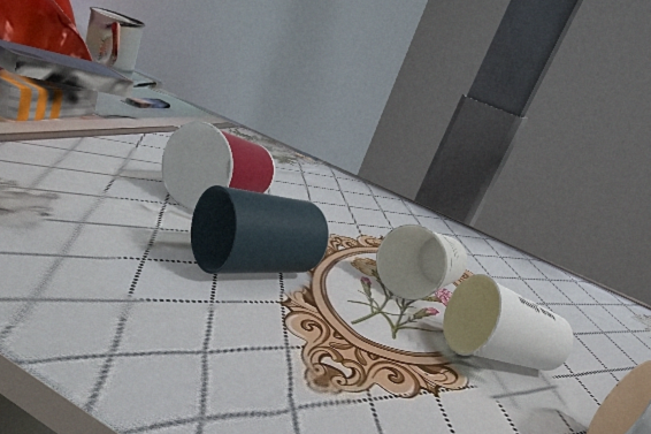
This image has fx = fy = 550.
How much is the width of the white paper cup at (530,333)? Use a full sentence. To grasp the white paper cup at (530,333), the gripper must open about 0.059 meters.
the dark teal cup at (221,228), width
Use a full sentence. The physical width of the dark teal cup at (221,228) comes out to 0.065 meters.
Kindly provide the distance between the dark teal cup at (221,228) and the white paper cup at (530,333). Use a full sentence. The Euclidean distance from the dark teal cup at (221,228) to the white paper cup at (530,333) measures 0.273 meters.
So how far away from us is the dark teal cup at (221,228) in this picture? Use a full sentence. The range from the camera to the dark teal cup at (221,228) is 0.489 meters.
